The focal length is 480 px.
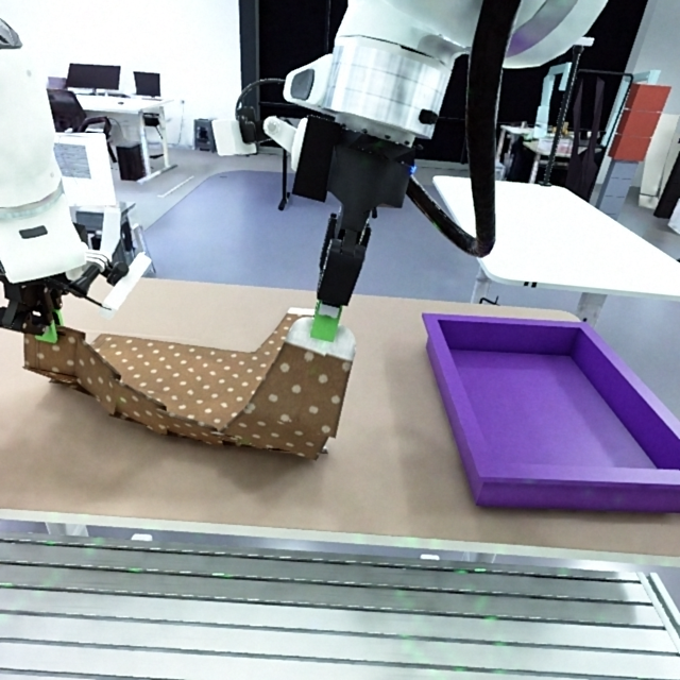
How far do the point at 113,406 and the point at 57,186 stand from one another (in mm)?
285

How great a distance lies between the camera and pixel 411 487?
0.585 meters

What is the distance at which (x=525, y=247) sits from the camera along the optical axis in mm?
1398

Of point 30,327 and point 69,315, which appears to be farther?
point 69,315

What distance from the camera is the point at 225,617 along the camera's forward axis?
56.9 cm

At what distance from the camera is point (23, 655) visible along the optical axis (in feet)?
1.711

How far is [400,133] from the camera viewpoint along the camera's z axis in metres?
0.356

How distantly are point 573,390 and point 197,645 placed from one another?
642mm

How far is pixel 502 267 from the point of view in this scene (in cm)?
124.7

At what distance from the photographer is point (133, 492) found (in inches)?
21.58

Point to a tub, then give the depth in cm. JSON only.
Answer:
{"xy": [602, 451], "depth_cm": 66.0}

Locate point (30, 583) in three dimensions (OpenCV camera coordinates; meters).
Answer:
(-0.377, 0.297, 0.588)

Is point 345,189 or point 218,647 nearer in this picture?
point 345,189

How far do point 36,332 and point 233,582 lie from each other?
0.379 m

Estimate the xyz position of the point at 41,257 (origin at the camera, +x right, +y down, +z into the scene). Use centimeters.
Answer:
(-25.5, -7.0, 41.3)

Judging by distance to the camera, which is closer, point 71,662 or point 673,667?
point 71,662

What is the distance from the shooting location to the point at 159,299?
0.950 meters

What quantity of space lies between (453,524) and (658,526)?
244 millimetres
